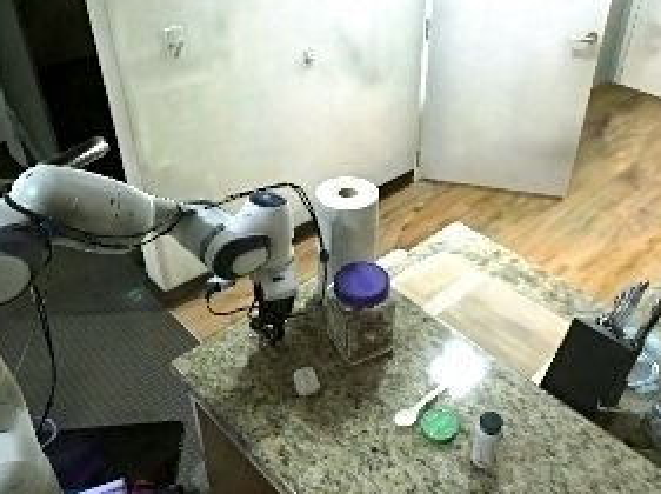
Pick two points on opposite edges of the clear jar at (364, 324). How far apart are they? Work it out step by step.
Actual size ≈ 13.7 cm
Opposite edges: (329, 322), (394, 326)
Size in the image = √((394 − 329)² + (326 − 322)²) = 65 px
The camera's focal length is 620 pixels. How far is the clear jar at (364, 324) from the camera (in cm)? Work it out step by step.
Distance from the camera = focal length × actual size ÷ size in the image = 620 × 13.7 ÷ 65 = 130.7 cm
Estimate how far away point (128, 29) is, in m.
2.110
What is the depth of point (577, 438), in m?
1.163
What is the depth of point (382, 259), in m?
2.086
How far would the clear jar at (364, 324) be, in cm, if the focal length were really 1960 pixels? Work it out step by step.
Distance from the camera = focal length × actual size ÷ size in the image = 1960 × 13.7 ÷ 65 = 413.1 cm
